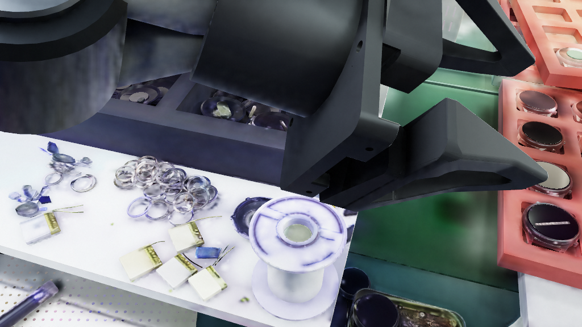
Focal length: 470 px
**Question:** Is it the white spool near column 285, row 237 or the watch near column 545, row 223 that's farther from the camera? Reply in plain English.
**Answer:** The watch is more distant.

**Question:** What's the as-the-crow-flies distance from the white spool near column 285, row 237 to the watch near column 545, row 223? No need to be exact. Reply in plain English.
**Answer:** Roughly 0.28 meters in a straight line.

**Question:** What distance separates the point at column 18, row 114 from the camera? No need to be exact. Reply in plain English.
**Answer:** Close to 0.14 meters.

